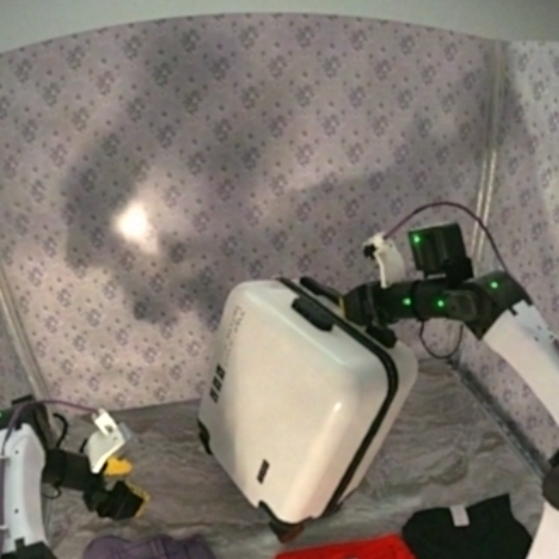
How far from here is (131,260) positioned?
35.00 inches

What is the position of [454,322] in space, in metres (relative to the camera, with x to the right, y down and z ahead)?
(0.524, 0.122, 1.158)

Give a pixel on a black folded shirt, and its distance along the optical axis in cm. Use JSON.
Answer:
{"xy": [454, 549], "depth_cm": 61.0}

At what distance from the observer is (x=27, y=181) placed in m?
0.76

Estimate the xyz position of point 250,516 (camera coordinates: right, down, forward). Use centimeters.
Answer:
(-6.5, 47.9, 74.4)

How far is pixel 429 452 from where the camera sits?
864 millimetres

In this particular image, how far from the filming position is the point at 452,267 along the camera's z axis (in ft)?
1.56

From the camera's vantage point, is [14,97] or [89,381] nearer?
[14,97]

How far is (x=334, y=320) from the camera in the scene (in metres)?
0.62

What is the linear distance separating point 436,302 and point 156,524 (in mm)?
697

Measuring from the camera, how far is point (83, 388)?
99.6cm

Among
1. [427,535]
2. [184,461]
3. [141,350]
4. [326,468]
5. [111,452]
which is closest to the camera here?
[111,452]

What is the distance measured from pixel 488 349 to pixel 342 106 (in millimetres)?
763

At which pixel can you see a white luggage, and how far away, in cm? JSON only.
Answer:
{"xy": [319, 410], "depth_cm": 52.5}

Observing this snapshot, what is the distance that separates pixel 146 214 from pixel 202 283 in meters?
0.21

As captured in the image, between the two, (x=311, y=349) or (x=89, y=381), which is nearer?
(x=311, y=349)

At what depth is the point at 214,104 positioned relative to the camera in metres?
0.79

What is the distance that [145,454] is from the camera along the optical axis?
2.955 ft

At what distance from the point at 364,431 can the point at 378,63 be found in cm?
74.4
